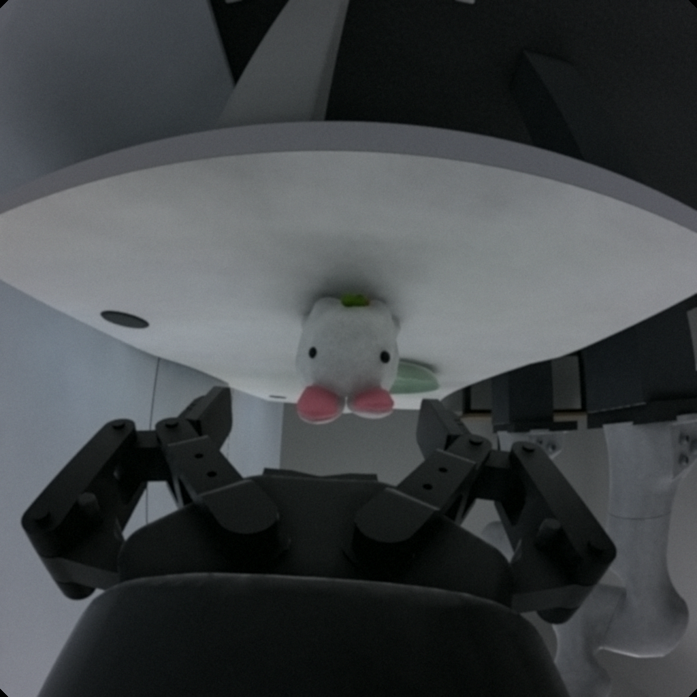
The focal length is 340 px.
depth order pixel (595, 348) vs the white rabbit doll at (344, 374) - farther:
pixel (595, 348)
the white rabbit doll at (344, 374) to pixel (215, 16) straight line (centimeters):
89.9
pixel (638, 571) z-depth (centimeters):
26.7
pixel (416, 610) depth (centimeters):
2.3
